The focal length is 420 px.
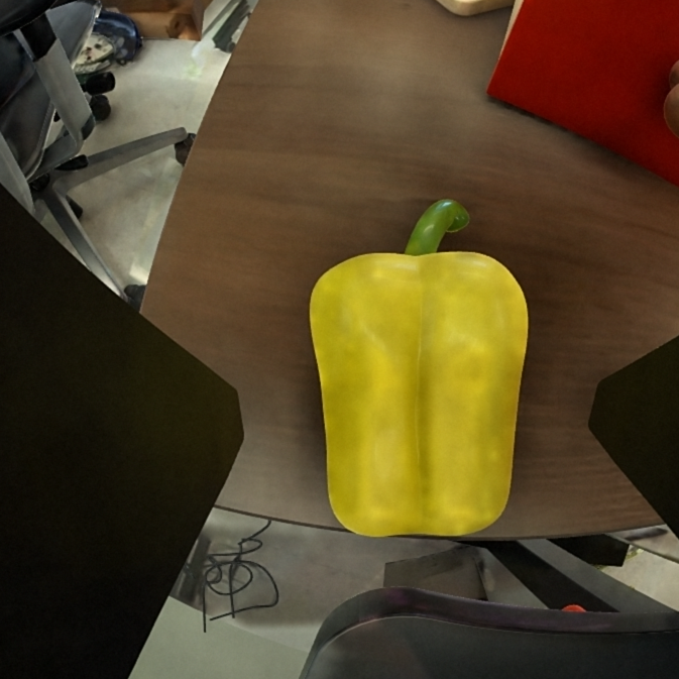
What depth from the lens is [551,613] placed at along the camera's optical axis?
0.091m

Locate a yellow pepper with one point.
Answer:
(443,382)

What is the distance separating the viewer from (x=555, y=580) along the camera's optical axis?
40.0cm

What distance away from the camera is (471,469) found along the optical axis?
2.78 inches

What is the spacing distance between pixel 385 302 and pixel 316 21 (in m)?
0.142

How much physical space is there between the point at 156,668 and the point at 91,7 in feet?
4.633

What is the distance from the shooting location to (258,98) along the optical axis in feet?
0.435

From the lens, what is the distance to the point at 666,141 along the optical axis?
0.102 m

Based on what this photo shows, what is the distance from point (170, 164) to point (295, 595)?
1.015 meters

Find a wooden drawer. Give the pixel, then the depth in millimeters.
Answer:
[652, 49], 74 millimeters

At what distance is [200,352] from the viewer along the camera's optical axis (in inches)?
4.56

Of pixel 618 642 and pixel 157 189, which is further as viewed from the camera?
pixel 157 189

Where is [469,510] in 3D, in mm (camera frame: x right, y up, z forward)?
(23, -32, 71)

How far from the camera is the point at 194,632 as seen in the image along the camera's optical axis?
29.22 inches

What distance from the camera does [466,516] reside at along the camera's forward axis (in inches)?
2.79

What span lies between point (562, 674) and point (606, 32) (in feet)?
0.565

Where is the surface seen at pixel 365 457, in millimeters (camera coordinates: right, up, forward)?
(4, -21, 73)

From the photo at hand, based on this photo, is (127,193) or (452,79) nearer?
(452,79)

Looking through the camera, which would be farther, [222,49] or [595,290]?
[222,49]
